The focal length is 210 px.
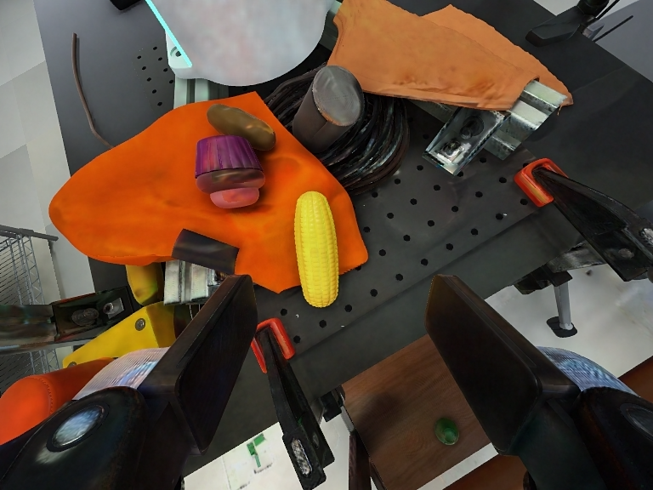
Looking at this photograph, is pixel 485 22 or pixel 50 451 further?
pixel 485 22

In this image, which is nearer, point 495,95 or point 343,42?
point 495,95

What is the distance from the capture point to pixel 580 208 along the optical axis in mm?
164

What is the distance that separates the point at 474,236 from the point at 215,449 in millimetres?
284

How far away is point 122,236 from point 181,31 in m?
0.178

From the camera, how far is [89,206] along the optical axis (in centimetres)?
15.5

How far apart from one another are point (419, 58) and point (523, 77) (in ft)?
0.261

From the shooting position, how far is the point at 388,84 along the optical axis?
0.181 metres

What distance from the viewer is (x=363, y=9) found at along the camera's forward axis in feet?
0.668

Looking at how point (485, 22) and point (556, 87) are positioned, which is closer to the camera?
point (556, 87)

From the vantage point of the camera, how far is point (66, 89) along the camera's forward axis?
12.72 inches

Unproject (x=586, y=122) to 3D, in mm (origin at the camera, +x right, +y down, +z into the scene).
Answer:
(254, -119, 210)

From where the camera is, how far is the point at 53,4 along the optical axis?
388mm

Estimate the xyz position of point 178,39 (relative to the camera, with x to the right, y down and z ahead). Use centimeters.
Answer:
(-12.8, -17.8, 18.6)

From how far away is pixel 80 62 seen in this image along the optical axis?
0.336 m

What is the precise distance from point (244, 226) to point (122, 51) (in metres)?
0.412

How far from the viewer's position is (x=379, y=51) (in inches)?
7.36
